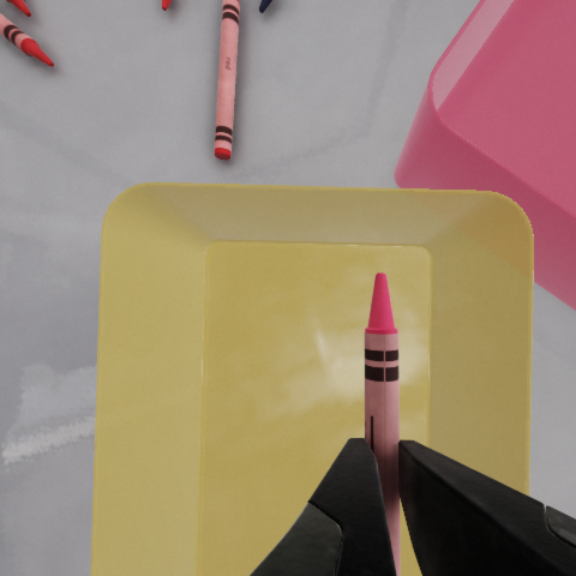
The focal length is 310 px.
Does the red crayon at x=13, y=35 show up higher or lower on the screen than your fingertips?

higher

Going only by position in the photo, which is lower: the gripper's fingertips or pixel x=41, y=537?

pixel x=41, y=537

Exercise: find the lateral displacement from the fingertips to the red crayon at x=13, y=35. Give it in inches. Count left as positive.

6.6

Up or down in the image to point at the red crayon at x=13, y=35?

up

